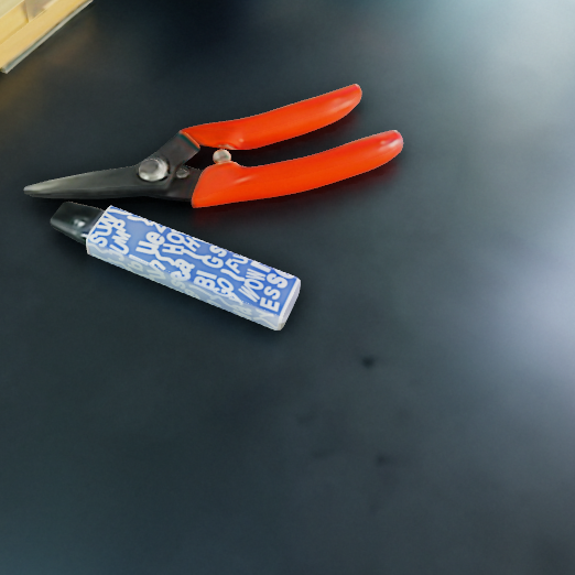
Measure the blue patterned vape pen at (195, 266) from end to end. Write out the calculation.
Real span ~ 10.9 cm
Edges: (56, 210), (292, 306)
Span in pixels = sqrt((292 - 56)**2 + (306 - 210)**2) = 255 px
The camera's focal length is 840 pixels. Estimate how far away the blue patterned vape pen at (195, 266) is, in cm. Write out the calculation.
Distance = focal length * real span / span in pixels = 840 * 10.9 / 255 = 35.9 cm
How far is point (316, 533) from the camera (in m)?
0.280
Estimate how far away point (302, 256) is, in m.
0.359
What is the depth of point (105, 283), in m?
0.347
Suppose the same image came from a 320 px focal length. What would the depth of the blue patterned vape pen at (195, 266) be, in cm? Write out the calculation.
Distance = focal length * real span / span in pixels = 320 * 10.9 / 255 = 13.7 cm
